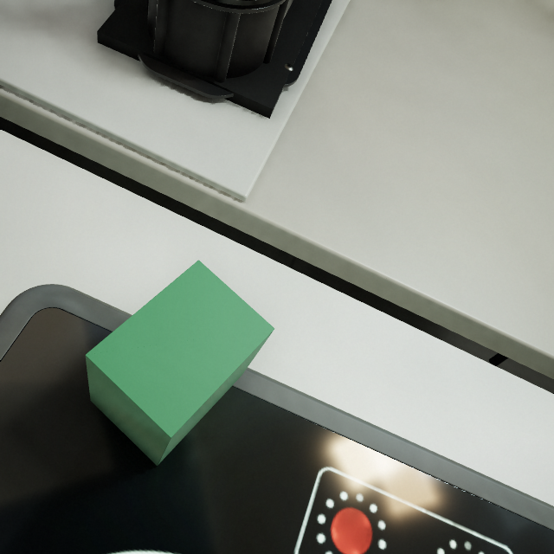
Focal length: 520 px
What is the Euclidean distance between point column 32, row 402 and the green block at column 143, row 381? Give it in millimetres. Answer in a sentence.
It's about 48 mm.

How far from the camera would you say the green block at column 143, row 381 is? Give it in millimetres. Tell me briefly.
Somewhere near 118 mm.

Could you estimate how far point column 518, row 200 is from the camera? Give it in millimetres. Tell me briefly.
Close to 433 mm.

